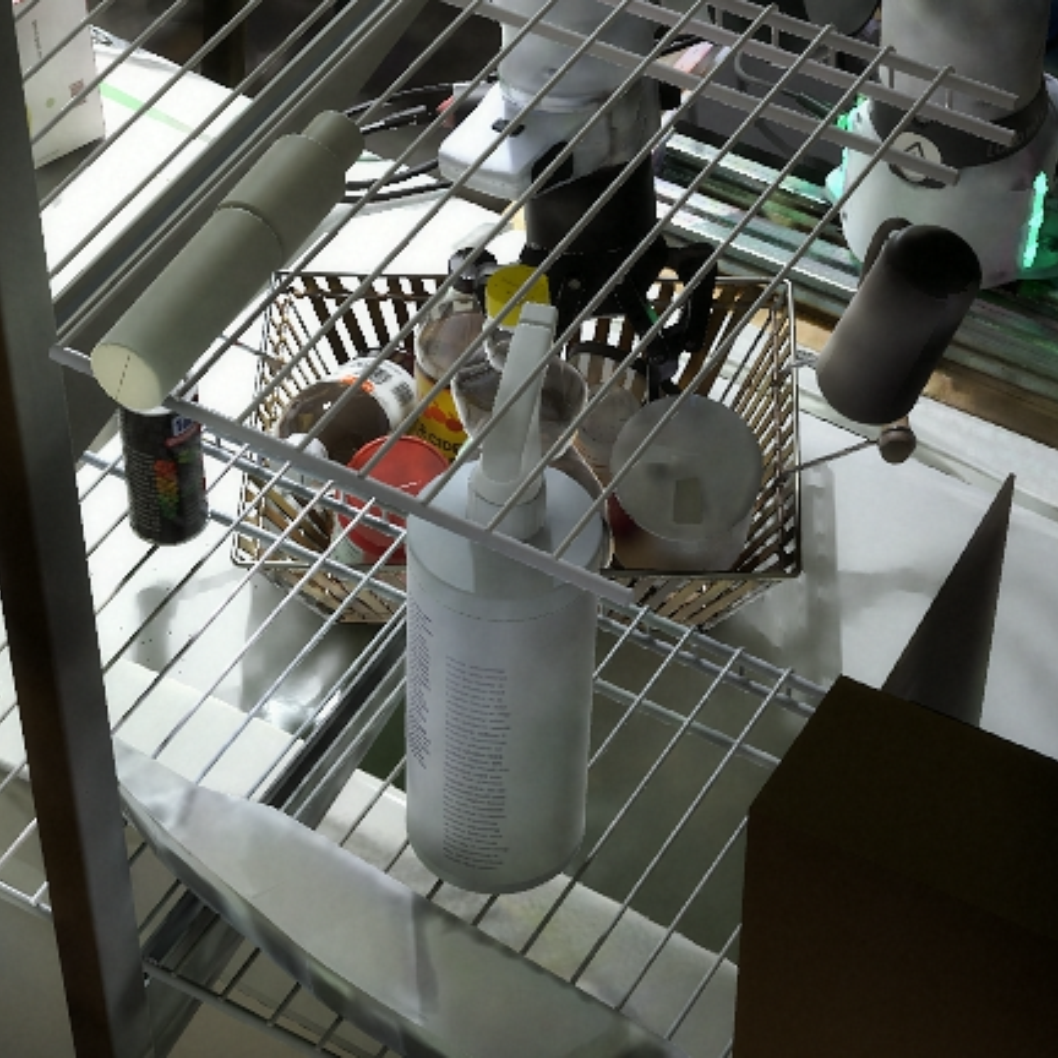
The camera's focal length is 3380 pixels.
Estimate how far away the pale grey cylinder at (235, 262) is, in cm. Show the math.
Physical size ≈ 2.9 cm
Endpoints: (200, 230), (262, 286)
Apparent size = √((262 − 200)² + (286 − 230)²) = 84 px
Depth = focal length × physical size / apparent size = 3380 × 2.9 / 84 = 116.7 cm
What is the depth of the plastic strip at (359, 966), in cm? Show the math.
Physical size ≈ 6.2 cm
Endpoints: (333, 1011), (407, 886)
Apparent size = √((407 − 333)² + (1011 − 886)²) = 145 px
Depth = focal length × physical size / apparent size = 3380 × 6.2 / 145 = 144.5 cm
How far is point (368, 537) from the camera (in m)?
1.93
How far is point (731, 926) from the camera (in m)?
1.87
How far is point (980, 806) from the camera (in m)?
0.98
